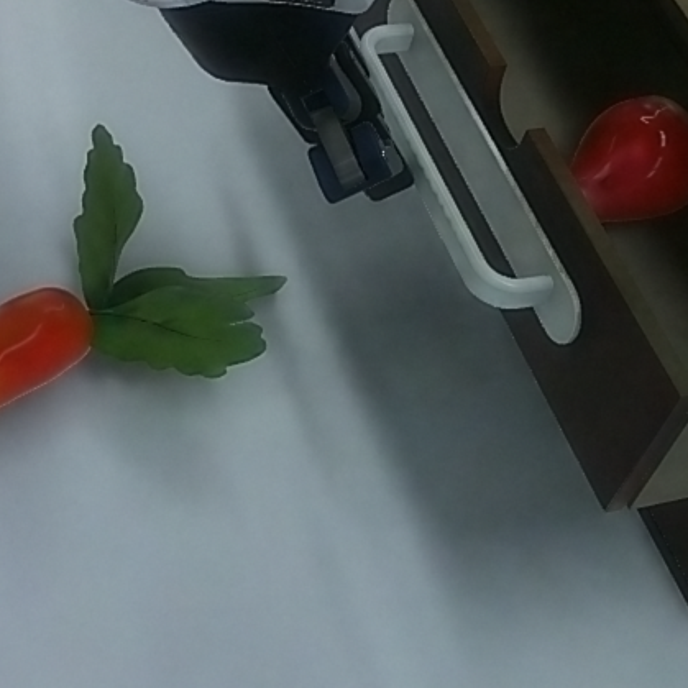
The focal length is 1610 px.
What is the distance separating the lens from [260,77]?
588 millimetres

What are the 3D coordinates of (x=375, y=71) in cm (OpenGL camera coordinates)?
(1.4, 12.5, -73.1)

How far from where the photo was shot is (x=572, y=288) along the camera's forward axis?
26.11 inches

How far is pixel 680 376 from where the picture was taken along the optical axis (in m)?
0.615

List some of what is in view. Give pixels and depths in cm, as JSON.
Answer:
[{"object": "carrot", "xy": [53, 329], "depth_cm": 75.8}]

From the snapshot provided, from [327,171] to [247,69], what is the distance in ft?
0.169

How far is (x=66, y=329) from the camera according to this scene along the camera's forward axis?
76.2cm

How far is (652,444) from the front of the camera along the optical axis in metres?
0.634

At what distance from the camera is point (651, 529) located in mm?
816

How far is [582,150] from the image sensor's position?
754 millimetres

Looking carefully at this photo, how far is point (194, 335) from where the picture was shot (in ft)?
2.535

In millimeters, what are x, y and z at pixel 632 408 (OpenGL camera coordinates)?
(114, -25, -640)
